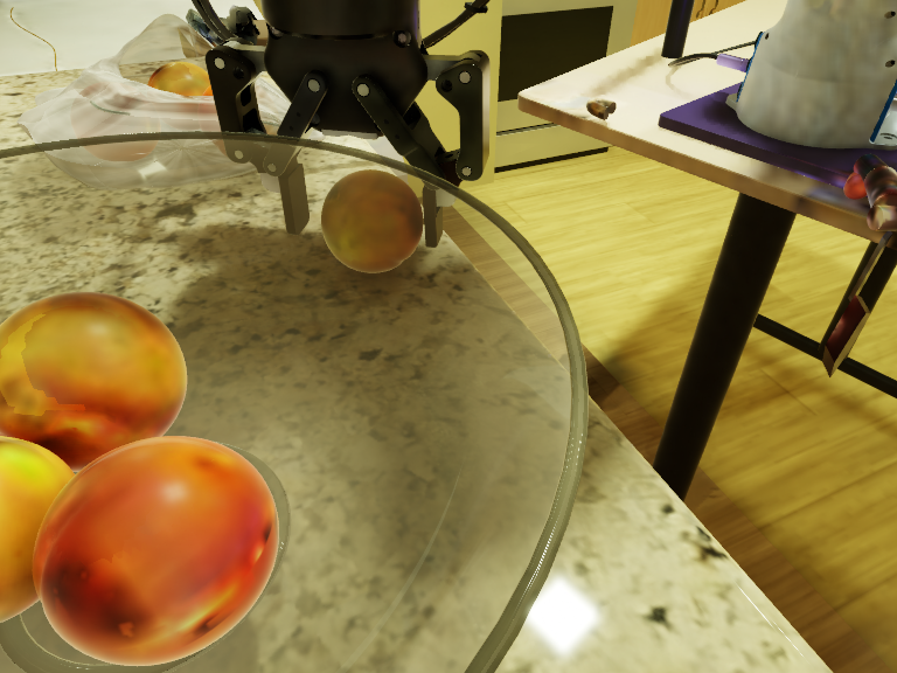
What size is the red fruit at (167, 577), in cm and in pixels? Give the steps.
Actual span ≈ 6.0 cm
Edge pixels: (116, 448), (197, 651)
Apparent span = √((197 − 116)² + (651 − 448)²) = 219 px
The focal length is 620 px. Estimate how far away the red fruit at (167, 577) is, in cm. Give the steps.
Depth = focal length × actual span ÷ apparent span = 620 × 6.0 ÷ 219 = 17.0 cm
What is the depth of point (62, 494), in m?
0.17
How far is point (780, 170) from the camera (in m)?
0.62
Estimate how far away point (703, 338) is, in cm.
87.0
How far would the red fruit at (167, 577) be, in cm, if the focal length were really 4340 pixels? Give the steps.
Depth = focal length × actual span ÷ apparent span = 4340 × 6.0 ÷ 219 = 118.9 cm
